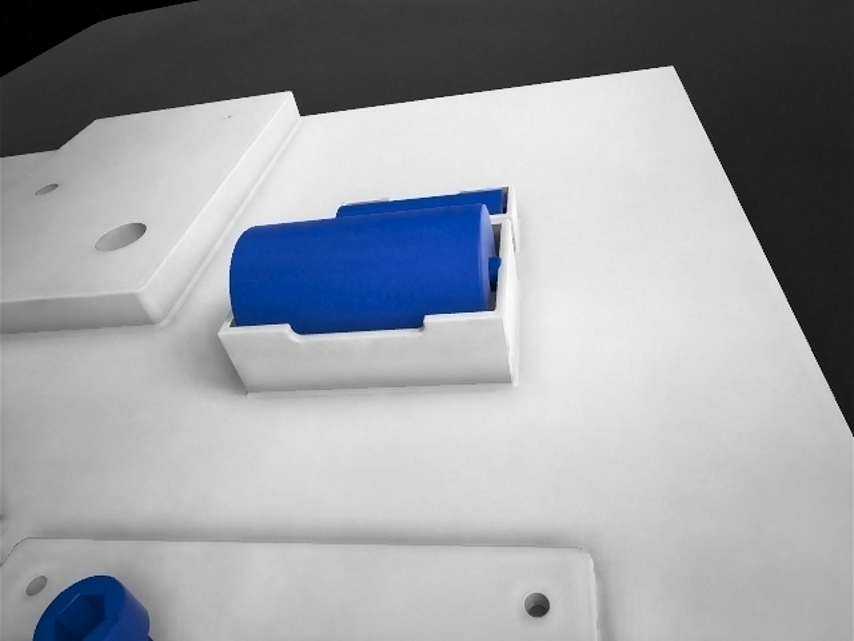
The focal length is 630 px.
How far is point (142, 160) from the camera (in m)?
0.26
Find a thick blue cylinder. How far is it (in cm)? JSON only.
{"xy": [422, 254], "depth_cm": 13.4}
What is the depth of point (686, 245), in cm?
16.9
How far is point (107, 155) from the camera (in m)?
0.27
